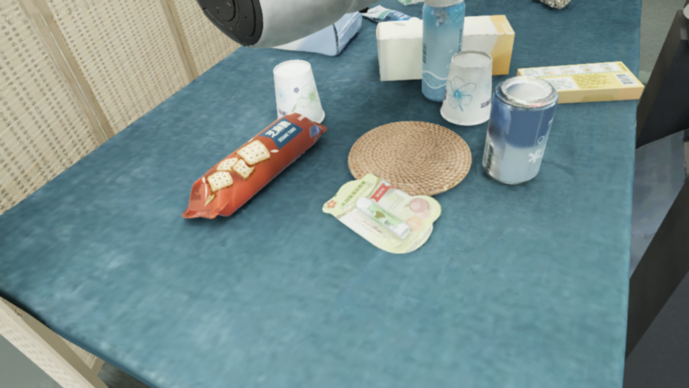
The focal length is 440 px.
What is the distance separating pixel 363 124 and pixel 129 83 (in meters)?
0.928

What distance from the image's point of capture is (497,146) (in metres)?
0.485

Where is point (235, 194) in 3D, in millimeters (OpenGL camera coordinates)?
(-124, 0, -497)

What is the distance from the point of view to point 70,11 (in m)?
1.053

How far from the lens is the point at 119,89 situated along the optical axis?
4.022ft

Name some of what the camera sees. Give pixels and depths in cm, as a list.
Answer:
- white paper cup (472, 75): 57.0 cm
- blue can (506, 139): 47.1 cm
- brown woven coaster (412, 151): 56.6 cm
- red biscuit pack (224, 178): 49.3 cm
- yellow flat box (611, 79): 62.9 cm
- green lip balm pack (367, 197): 51.2 cm

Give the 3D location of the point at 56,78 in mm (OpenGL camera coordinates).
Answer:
(-671, 269, -1018)

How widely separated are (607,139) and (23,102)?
42.88 inches

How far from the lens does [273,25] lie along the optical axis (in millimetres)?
264

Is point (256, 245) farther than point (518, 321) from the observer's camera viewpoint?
Yes

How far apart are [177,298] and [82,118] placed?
34.41 inches

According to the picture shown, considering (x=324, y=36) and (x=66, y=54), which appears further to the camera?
(x=66, y=54)

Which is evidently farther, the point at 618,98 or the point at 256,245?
the point at 618,98

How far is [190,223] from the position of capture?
51.7cm

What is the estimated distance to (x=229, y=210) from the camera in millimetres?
501

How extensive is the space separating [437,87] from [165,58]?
3.585 ft

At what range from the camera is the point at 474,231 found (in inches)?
18.44

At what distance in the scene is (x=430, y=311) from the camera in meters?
0.402
